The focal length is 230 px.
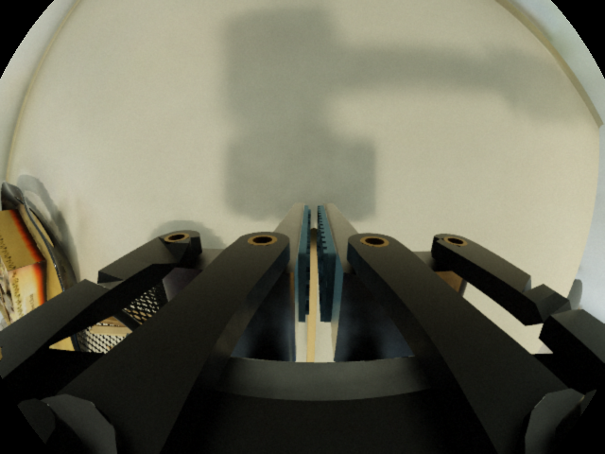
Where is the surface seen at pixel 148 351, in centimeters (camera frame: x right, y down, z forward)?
(-1.4, 1.2, 1.6)

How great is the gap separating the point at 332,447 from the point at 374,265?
27 millimetres

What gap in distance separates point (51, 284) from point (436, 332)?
0.41 meters

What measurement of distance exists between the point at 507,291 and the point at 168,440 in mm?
45

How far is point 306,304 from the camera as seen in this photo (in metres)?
0.06

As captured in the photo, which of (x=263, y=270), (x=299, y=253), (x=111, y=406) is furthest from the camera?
(x=299, y=253)

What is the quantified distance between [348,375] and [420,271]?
0.02 metres

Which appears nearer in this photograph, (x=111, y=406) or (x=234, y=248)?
(x=111, y=406)

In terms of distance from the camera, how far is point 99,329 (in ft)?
0.28

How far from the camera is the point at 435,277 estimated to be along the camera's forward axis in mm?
30

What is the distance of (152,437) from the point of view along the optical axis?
0.028ft

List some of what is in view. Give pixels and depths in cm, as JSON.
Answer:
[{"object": "tray", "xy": [58, 259], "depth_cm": 15.1}]

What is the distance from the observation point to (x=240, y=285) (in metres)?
0.03

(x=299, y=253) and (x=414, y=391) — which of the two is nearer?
(x=414, y=391)

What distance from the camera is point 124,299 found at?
0.089 feet

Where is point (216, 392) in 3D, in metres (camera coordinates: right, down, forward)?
(-0.008, 0.016, 0.017)

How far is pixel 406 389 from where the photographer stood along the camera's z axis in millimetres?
18

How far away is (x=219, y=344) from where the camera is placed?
20 millimetres
